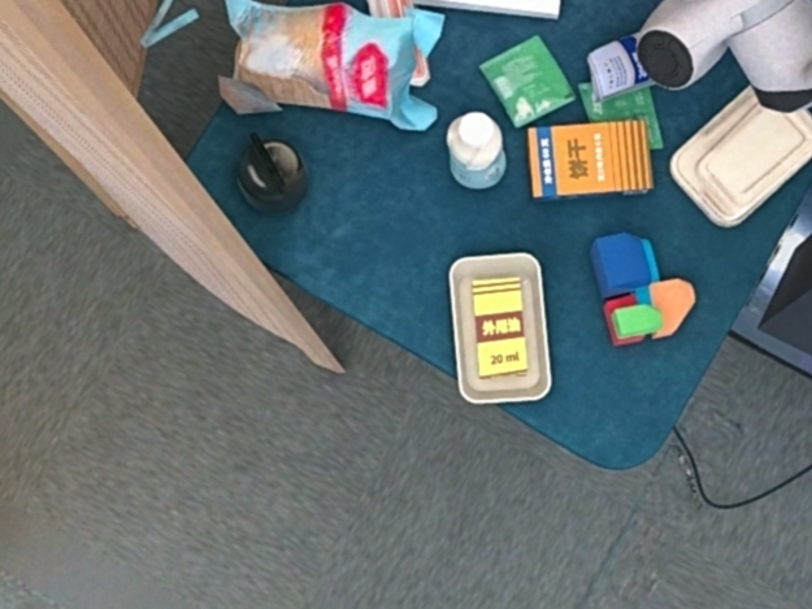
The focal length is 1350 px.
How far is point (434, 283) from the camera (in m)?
1.684
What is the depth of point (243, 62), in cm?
163.2
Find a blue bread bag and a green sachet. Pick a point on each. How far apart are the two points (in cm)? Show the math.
Blue bread bag: pixel (285, 64), depth ≈ 161.9 cm
Green sachet: pixel (521, 91), depth ≈ 172.3 cm
Difference across the image ≈ 28.5 cm
Depth difference = 172.3 − 161.9 = 10.4 cm
Distance = √(difference across the image² + depth difference²) = √(28.5² + 10.4²) = 30.3 cm
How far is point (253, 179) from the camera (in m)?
1.632
